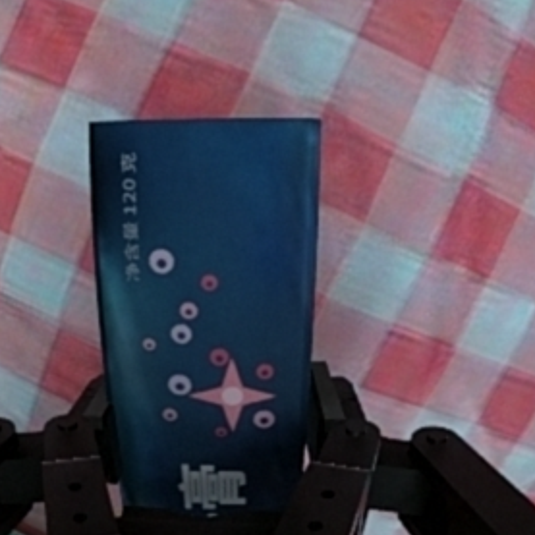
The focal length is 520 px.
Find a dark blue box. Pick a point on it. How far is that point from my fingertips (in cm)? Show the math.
Where the fingertips would meet: pixel (221, 394), depth: about 15.2 cm
Dark blue box: pixel (205, 194), depth: about 11.5 cm
Ahead = object depth - fingertip depth = 11.5 - 15.2 = -3.7 cm
Right of the fingertips: about -0.1 cm
Down from the fingertips: about -6.1 cm
Distance = sqrt(ahead^2 + right^2 + down^2) = sqrt((-3.7)^2 + (-0.1)^2 + (-6.1)^2) = 7.1 cm
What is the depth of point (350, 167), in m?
0.19
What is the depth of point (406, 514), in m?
0.10
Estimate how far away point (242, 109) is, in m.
0.18
